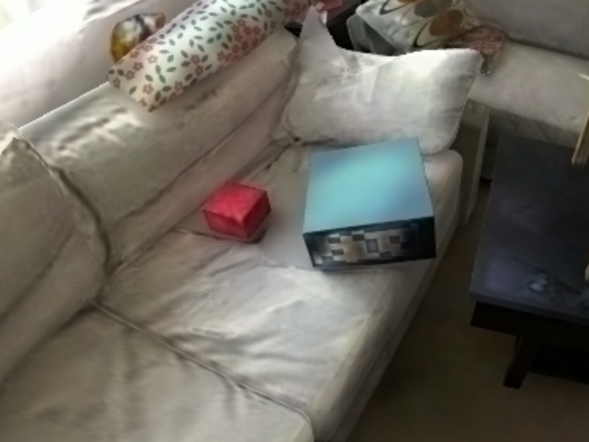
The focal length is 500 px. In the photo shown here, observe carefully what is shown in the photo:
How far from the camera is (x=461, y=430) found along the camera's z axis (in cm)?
107.5

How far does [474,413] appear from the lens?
1104 millimetres

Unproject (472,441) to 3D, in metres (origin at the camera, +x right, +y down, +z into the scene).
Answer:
(0.418, 0.526, 1.049)

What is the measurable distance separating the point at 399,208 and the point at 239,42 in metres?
0.664

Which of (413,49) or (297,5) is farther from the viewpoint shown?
(413,49)

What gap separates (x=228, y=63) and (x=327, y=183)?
48.4 centimetres

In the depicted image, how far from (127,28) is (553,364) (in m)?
1.460

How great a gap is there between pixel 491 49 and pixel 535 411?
4.098ft

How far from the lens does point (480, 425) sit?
3.529 ft

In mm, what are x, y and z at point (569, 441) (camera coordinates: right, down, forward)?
(663, 540, 998)

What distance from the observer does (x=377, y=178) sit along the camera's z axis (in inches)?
42.52

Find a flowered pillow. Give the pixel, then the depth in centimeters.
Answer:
(205,38), 124.0 centimeters

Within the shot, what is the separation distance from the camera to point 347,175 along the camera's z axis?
43.77 inches

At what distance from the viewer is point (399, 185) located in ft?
3.435

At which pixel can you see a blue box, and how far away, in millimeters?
[386, 250], 1015 millimeters

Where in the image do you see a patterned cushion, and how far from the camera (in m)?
[406,19], 1.571 m

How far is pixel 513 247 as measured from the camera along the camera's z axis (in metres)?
0.970

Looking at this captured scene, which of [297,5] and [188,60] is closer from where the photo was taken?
[188,60]

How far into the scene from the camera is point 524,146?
4.071 feet
